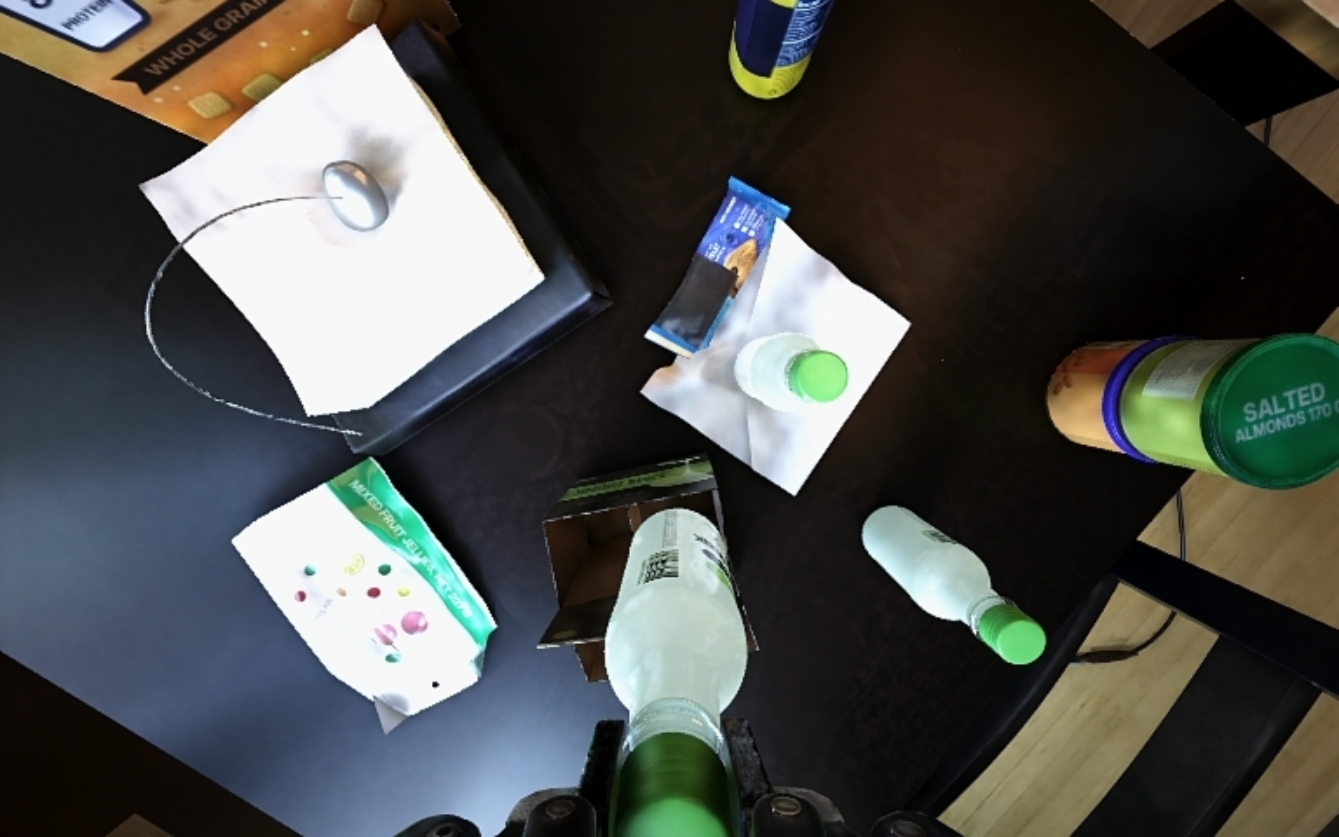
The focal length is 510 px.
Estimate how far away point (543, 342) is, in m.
0.39
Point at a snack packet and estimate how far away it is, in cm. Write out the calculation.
Location: (689, 311)
Endpoints: (674, 353), (761, 191)
Span in pixels = √((761 - 674)² + (353 - 191)²) = 184 px
Physical span ≈ 13.7 cm
Depth = focal length · physical span / span in pixels = 510 · 13.7 / 184 = 38.0 cm
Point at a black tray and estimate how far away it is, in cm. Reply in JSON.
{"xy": [480, 356], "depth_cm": 37.9}
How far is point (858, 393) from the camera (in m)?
0.41
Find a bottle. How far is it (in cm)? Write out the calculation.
Location: (665, 621)
Endpoints: (606, 636), (745, 636)
Span in pixels = 745 - 606 = 139 px
Physical span ≈ 4.6 cm
Depth = focal length · physical span / span in pixels = 510 · 4.6 / 139 = 16.9 cm
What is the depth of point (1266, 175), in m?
0.39
